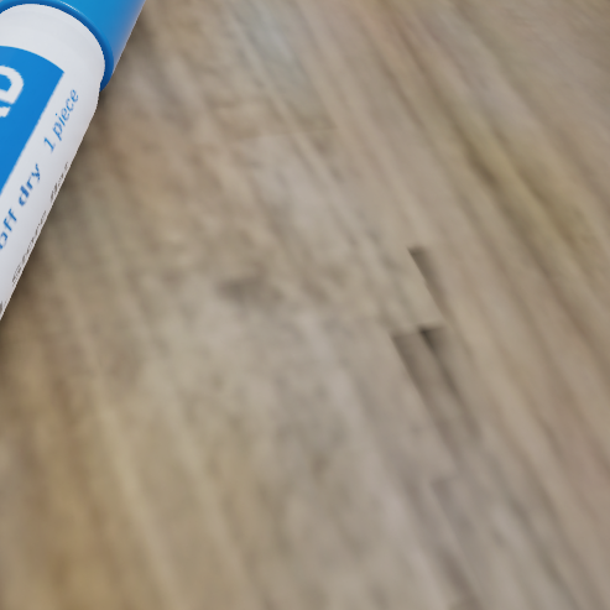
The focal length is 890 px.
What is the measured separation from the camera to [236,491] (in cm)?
9.5

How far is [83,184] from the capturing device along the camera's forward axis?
4.69 inches

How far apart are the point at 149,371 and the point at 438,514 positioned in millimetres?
35

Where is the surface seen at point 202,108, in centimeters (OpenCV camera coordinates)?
(-1.5, -3.0, 13.3)

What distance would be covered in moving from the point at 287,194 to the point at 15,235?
4.0 cm

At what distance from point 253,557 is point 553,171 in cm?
7.7

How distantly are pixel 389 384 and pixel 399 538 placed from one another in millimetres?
19

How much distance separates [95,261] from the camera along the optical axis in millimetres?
111

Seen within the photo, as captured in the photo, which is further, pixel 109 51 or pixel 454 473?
pixel 109 51

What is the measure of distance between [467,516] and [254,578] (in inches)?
0.91

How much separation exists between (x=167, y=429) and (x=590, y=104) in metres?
0.10

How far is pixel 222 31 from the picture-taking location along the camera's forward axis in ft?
0.48

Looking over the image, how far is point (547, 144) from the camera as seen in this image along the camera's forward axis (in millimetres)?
140

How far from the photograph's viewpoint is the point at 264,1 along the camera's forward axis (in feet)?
0.51

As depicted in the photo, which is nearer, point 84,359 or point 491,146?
point 84,359

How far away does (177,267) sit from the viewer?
0.11 m

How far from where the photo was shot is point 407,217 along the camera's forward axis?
0.12m

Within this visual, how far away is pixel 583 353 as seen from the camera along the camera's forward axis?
11.3 cm

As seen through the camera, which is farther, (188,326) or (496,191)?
(496,191)

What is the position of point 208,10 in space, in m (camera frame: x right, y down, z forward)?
(-0.017, -0.050, 0.150)

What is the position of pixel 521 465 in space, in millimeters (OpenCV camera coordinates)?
(24, 18, 101)
